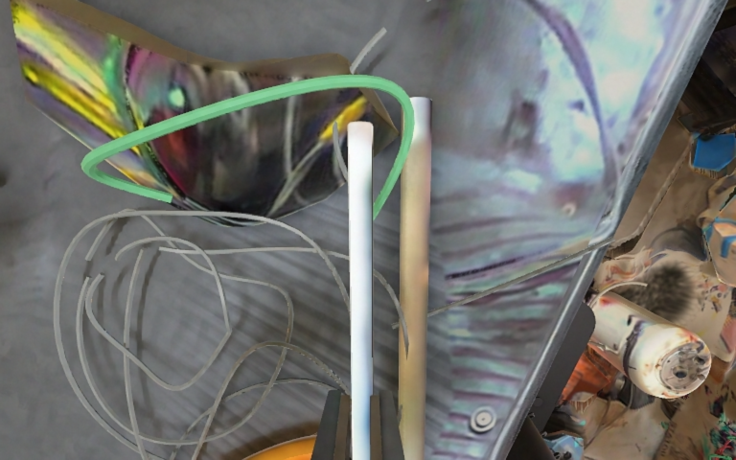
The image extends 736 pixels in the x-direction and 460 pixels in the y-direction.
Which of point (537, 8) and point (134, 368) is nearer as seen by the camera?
point (537, 8)

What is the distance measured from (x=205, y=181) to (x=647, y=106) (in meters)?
0.218

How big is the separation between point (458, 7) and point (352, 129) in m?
0.109

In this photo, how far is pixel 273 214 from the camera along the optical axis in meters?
0.160

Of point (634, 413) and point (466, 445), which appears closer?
point (466, 445)

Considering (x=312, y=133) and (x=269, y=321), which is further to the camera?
(x=269, y=321)

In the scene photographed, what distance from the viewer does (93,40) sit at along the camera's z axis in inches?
5.41

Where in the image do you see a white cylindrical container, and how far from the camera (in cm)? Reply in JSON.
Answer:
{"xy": [666, 351], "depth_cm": 89.0}

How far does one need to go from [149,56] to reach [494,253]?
18.7cm

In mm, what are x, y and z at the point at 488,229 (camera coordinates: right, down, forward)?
(65, 0, 176)

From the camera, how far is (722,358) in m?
1.067

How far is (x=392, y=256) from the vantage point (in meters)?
0.179

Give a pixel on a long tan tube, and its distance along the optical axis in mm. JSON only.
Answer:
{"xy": [412, 450], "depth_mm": 177}

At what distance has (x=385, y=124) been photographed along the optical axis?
6.05 inches

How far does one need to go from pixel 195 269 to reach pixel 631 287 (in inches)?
57.61

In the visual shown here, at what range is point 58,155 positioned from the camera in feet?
0.559

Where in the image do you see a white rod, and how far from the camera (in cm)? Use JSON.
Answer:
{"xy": [361, 333], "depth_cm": 10.9}

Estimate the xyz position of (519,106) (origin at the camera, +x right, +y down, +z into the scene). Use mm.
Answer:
(77, -62, 166)

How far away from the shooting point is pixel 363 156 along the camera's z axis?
10.0 cm

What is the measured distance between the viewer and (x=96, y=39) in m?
0.137
